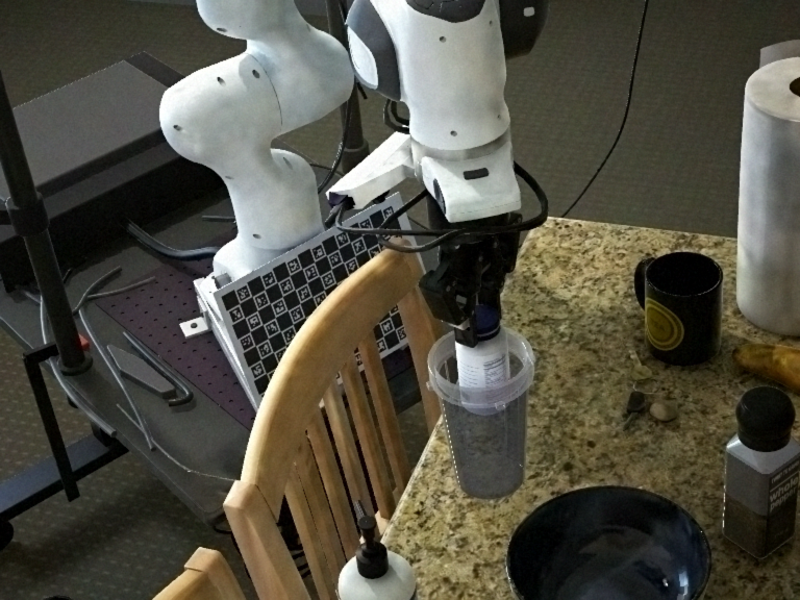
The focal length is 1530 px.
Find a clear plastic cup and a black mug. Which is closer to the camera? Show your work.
Clear plastic cup: at (493, 440), depth ≈ 149.0 cm
Black mug: at (674, 310), depth ≈ 163.9 cm
Comparison: 149.0 < 163.9
Closer to the camera: clear plastic cup
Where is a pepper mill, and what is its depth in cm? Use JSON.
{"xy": [748, 485], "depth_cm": 140.7}
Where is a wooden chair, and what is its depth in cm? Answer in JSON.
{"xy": [260, 475], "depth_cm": 152.1}
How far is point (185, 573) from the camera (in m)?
1.422
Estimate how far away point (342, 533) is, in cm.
177.9
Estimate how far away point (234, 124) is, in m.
1.819
